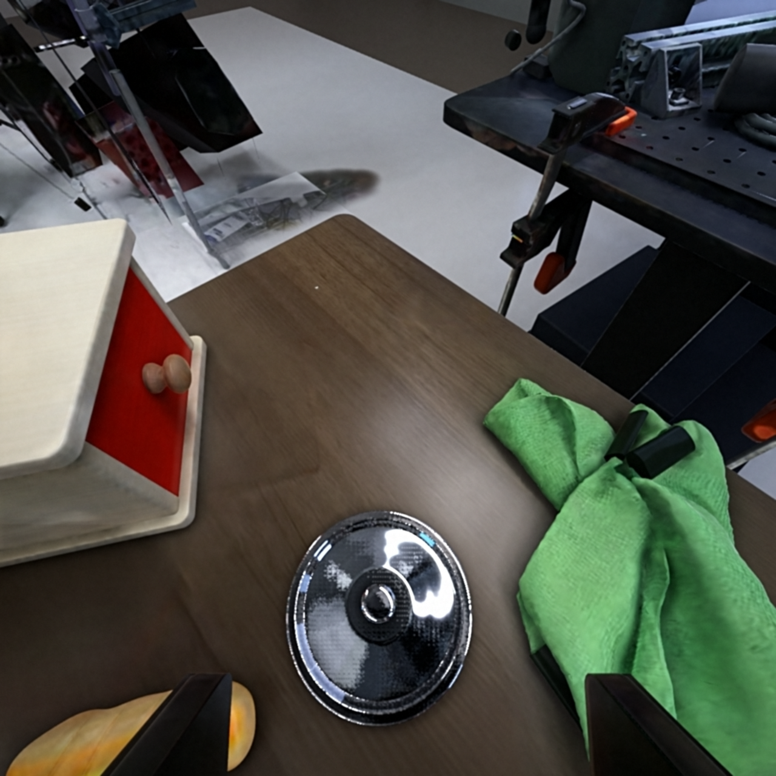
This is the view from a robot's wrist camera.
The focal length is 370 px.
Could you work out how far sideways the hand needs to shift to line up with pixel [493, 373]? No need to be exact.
right by 8 centimeters

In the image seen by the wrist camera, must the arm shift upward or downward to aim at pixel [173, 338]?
up

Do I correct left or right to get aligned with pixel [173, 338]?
left

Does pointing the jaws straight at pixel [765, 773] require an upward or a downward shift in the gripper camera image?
down

